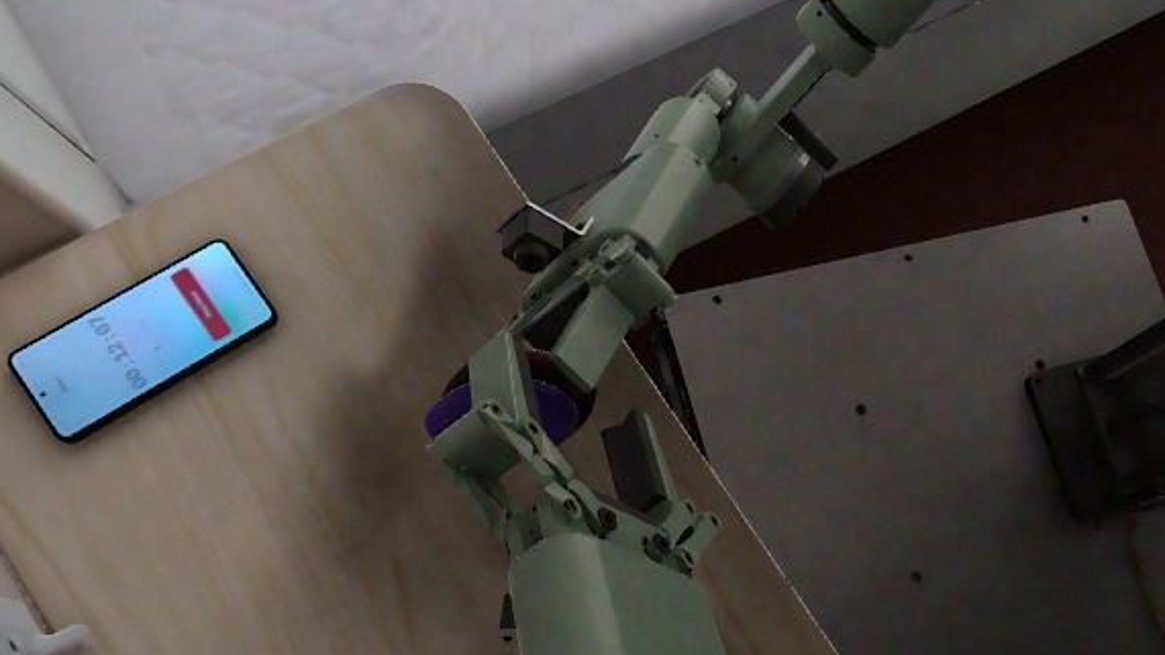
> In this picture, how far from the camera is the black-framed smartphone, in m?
0.74
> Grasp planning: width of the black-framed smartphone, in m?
0.08
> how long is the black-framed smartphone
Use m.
0.16
